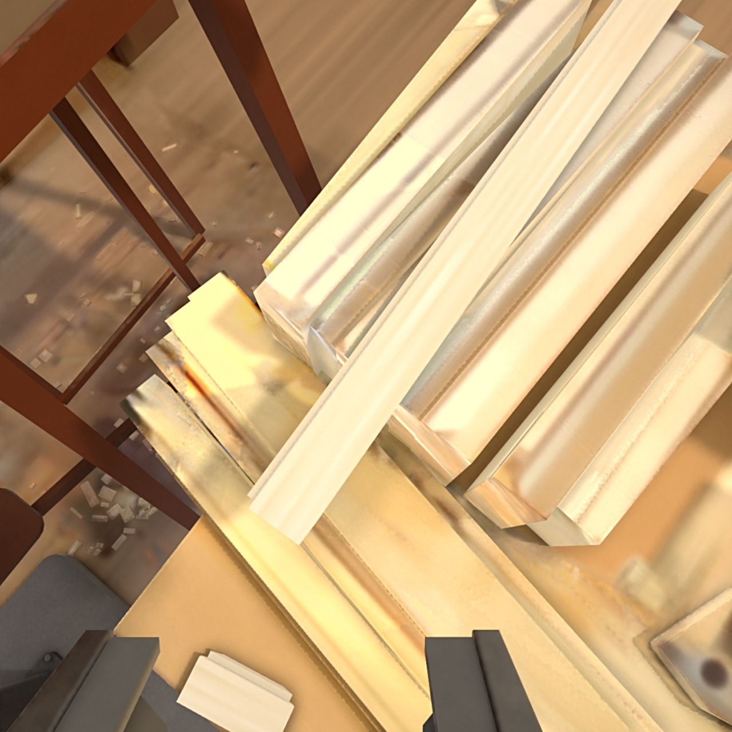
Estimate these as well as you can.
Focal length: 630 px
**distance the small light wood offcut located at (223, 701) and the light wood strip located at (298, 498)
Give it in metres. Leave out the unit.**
0.132

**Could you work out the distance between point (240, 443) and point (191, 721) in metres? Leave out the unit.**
0.891

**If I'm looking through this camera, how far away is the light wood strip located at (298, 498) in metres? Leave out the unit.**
0.210

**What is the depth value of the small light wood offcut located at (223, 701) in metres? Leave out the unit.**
0.280

